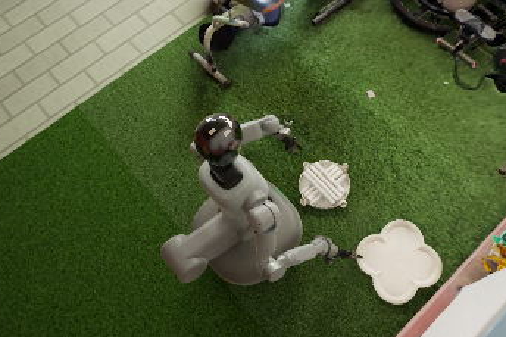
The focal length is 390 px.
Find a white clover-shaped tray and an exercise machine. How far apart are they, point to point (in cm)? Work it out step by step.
White clover-shaped tray: at (400, 267), depth ≈ 220.3 cm
Exercise machine: at (475, 33), depth ≈ 259.9 cm
Gap in the image plane ≈ 160.5 cm
Depth gap = 259.9 − 220.3 = 39.6 cm
Straight-line distance = √(gap in the image plane² + depth gap²) = √(160.5² + 39.6²) = 165.3 cm
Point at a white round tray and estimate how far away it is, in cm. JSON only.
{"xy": [328, 205], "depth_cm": 239.4}
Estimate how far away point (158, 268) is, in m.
2.31
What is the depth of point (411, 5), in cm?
299.9
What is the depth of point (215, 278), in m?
2.27
